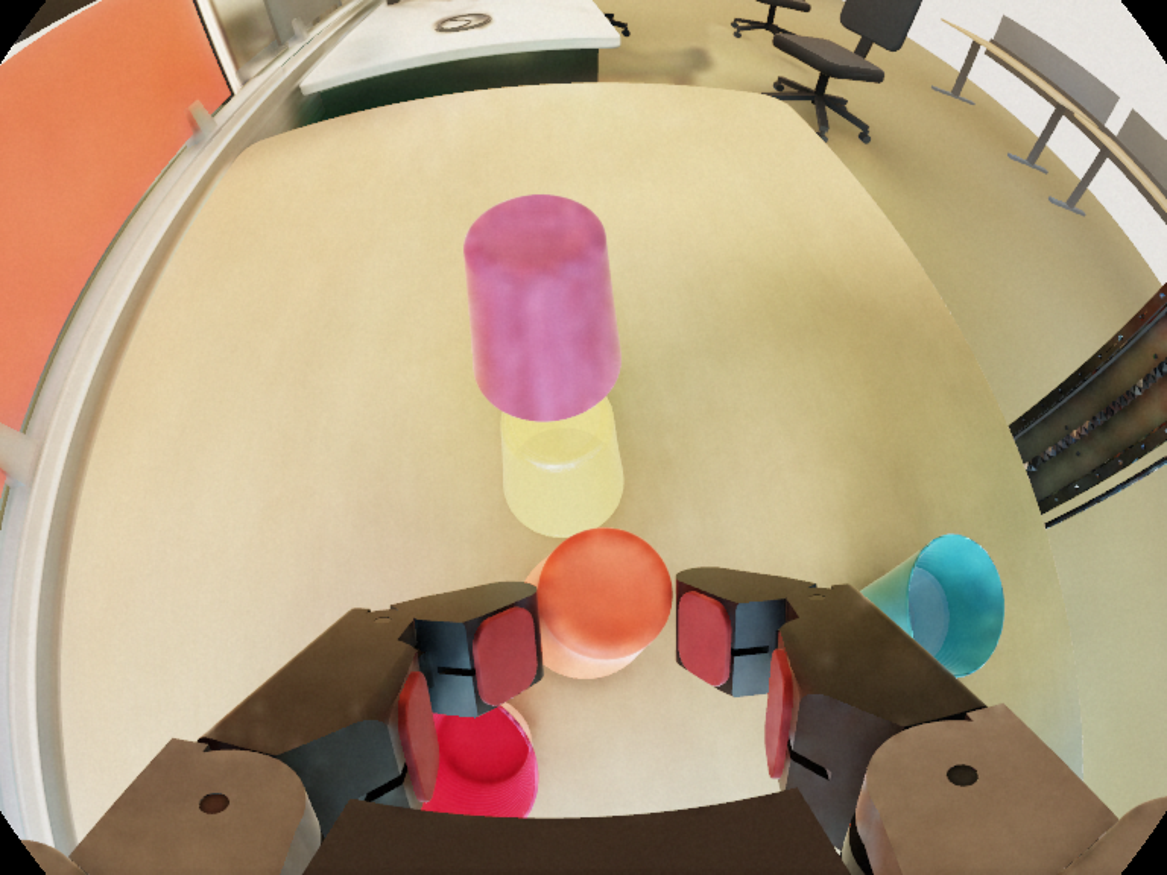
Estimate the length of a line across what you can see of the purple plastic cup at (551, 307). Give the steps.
Physical size ≈ 6.0 cm
Endpoints: (468, 314), (613, 302)
Size in the image = √((613 − 468)² + (314 − 302)²) = 145 px
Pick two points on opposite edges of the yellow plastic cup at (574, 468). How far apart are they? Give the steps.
Physical size ≈ 6.6 cm
Endpoints: (502, 479), (621, 462)
Size in the image = √((621 − 502)² + (479 − 462)²) = 120 px
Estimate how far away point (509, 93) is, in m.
0.564
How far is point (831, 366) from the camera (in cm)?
34.3
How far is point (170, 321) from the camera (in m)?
0.379
